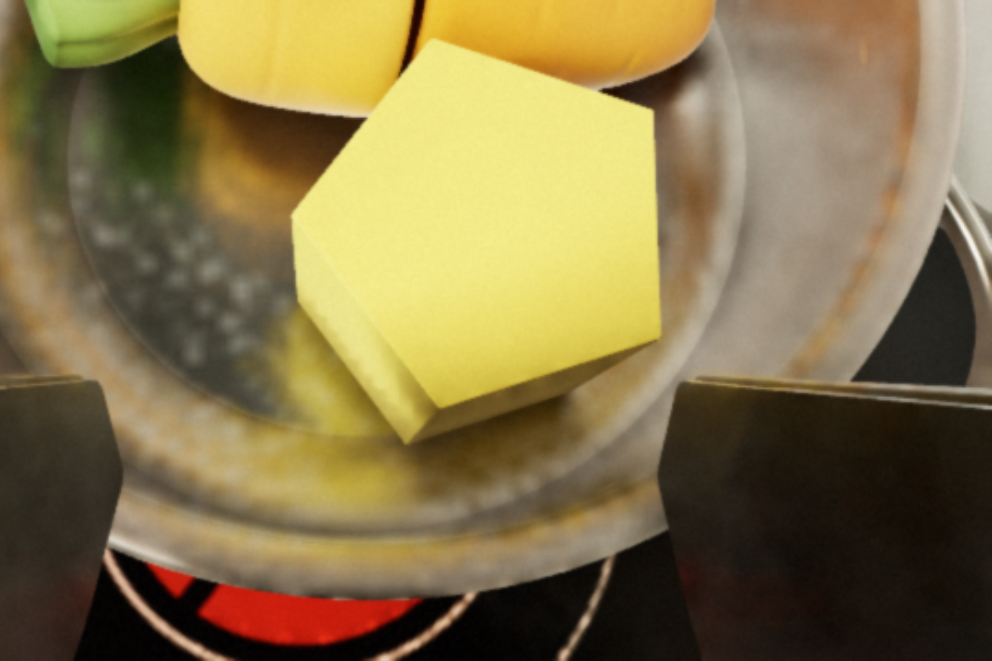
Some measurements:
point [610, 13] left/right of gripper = right
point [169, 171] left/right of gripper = left
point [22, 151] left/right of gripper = left
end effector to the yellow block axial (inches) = 1.0
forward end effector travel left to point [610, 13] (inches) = 2.6
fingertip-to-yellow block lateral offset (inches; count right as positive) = 0.2
